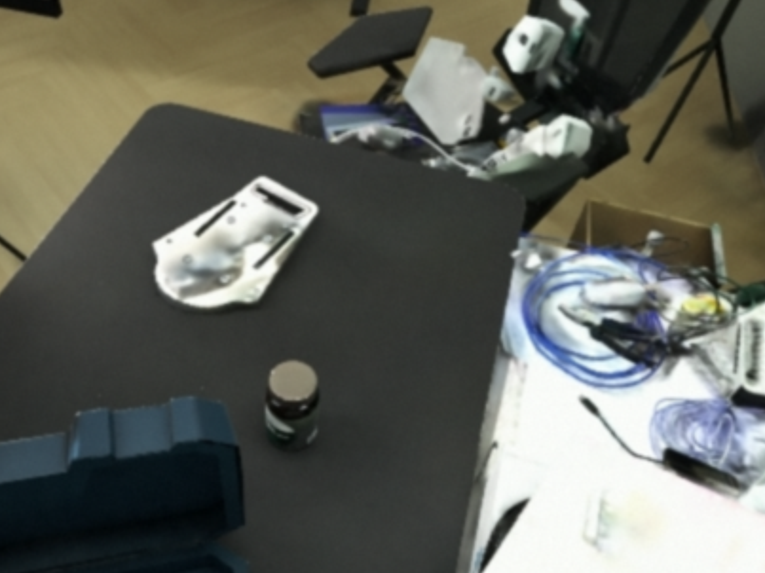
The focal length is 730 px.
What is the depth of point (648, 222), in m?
1.618
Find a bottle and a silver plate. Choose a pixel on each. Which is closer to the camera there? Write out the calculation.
Bottle: pixel (304, 420), depth ≈ 85.0 cm
Silver plate: pixel (194, 255), depth ≈ 107.1 cm
Compare the depths: 85.0 < 107.1
Closer: bottle
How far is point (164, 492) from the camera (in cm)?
71.3
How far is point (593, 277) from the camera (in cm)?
117.7
